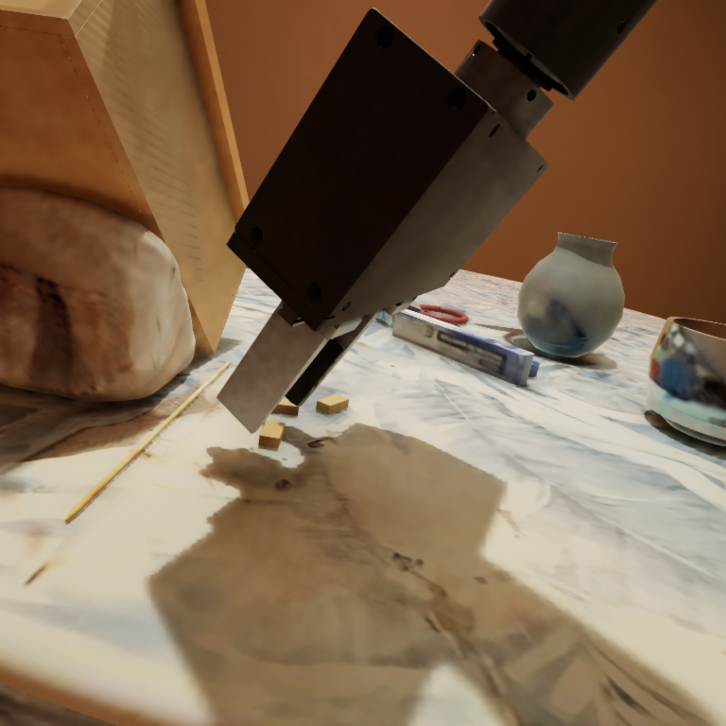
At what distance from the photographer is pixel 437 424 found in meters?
0.350

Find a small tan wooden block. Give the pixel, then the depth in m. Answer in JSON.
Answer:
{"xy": [276, 433], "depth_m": 0.286}

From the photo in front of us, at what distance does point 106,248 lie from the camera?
10.58 inches

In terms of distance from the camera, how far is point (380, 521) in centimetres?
23.7

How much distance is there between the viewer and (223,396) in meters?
0.269

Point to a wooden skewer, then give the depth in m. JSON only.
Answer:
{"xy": [117, 468], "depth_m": 0.237}

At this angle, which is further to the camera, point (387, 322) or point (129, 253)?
point (387, 322)

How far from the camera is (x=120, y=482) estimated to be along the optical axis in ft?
0.765

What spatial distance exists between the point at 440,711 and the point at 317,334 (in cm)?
14.2

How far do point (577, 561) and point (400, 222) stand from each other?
0.161 m

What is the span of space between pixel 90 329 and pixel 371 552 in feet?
0.588

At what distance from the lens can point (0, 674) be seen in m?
0.149

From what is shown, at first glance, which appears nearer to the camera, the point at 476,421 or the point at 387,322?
the point at 476,421

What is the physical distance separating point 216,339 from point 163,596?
24.1 centimetres

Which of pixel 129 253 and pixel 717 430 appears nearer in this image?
pixel 129 253

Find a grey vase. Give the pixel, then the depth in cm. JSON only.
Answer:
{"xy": [589, 283], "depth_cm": 54.0}

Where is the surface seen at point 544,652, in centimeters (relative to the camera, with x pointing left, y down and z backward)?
(-5.8, 9.3, -18.1)

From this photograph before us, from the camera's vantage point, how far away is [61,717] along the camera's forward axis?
0.476 feet

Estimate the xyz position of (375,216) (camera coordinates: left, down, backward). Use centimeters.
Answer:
(-0.4, -4.2, -16.4)

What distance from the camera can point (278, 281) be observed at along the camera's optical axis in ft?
0.596
